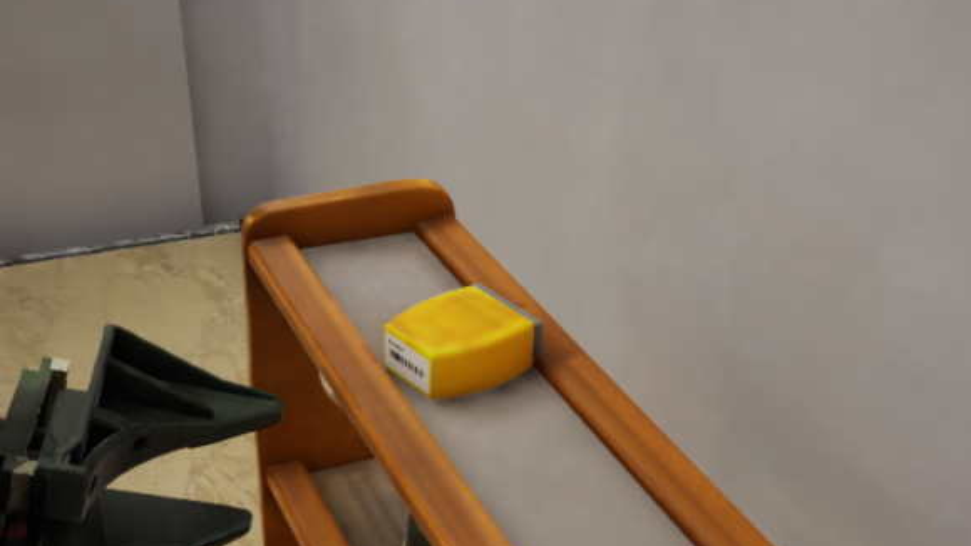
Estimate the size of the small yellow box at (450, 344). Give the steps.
True size ≈ 6.5 cm
Opposite edges: (385, 364), (538, 319)
Size in pixels = √((538 - 385)² + (364 - 319)²) = 159 px
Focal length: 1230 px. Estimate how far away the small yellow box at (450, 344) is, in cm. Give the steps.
Depth = focal length · true size / size in pixels = 1230 · 6.5 / 159 = 50.3 cm
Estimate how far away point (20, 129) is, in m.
1.14
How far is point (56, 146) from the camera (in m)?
1.16
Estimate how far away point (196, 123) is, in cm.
122.0
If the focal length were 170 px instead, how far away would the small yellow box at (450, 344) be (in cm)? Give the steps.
Depth = focal length · true size / size in pixels = 170 · 6.5 / 159 = 6.9 cm
